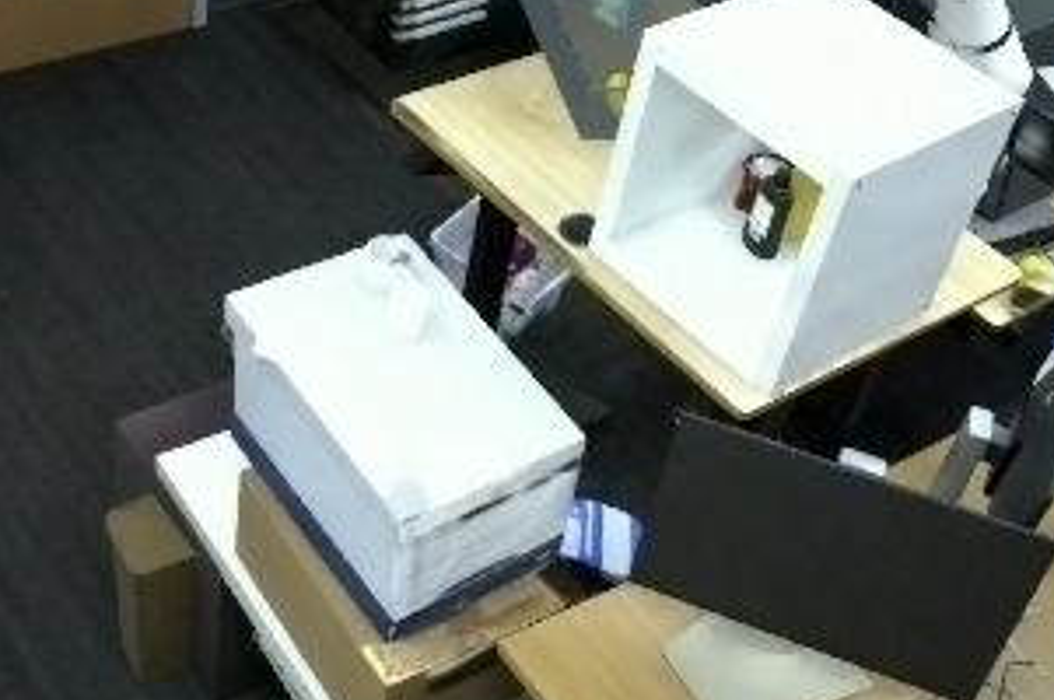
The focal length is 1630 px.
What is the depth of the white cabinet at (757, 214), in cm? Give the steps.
Actual size ≈ 56.7 cm
Endpoints: (685, 328), (885, 14)
Size in the image = √((885 - 685)² + (328 - 14)²) = 372 px
Distance from the camera = focal length × actual size / size in the image = 1630 × 56.7 / 372 = 248.4 cm
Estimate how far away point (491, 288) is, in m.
3.249
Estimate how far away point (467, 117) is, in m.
2.903
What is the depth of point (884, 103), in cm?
233.7
